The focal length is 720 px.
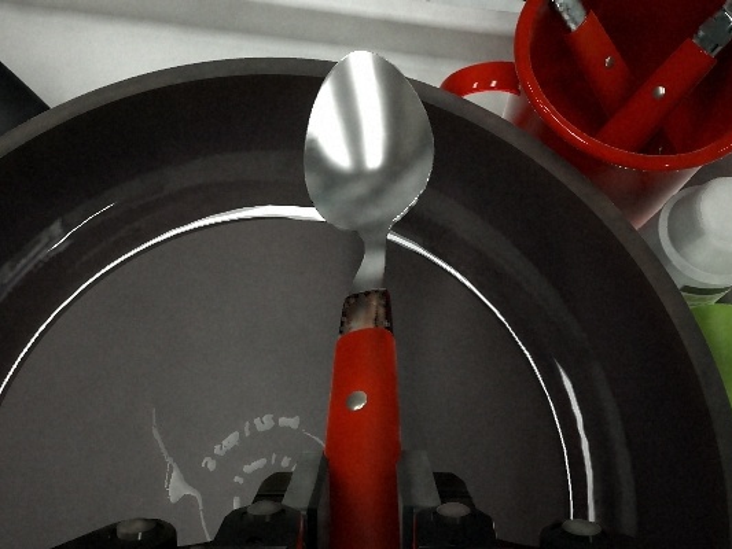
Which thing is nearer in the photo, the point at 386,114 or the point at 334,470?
the point at 334,470

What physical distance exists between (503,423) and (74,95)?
244mm

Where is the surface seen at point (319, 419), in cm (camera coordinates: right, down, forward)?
(-1.8, 5.7, 28.2)

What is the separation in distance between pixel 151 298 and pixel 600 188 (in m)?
0.184

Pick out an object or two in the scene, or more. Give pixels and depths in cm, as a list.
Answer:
- spoon (352,143): 22.7 cm

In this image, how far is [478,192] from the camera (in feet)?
0.949

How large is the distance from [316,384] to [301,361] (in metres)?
0.011

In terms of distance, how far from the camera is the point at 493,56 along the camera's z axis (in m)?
0.332

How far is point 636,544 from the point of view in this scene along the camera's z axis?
10.0cm

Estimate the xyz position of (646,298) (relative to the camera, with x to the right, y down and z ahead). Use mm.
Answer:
(97, 8, 249)

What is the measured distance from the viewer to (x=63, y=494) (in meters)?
0.274

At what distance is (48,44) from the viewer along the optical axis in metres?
0.347

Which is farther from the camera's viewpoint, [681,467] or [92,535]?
[681,467]

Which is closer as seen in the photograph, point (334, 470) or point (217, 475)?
point (334, 470)

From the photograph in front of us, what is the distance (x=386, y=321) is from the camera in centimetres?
16.9

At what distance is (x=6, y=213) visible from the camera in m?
0.279

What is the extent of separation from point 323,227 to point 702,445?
6.59 inches

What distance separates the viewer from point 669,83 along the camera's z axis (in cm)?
26.9
